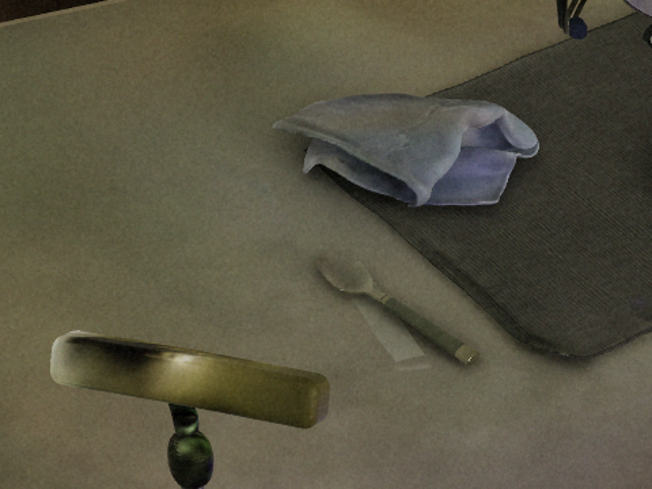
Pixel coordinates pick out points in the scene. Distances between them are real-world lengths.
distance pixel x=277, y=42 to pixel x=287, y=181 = 0.18 m
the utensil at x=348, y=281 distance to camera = 2.69 m
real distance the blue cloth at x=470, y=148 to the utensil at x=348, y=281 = 0.16 m
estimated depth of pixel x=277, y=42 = 2.93 m
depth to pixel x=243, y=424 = 2.57 m
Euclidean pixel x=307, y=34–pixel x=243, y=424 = 0.48 m
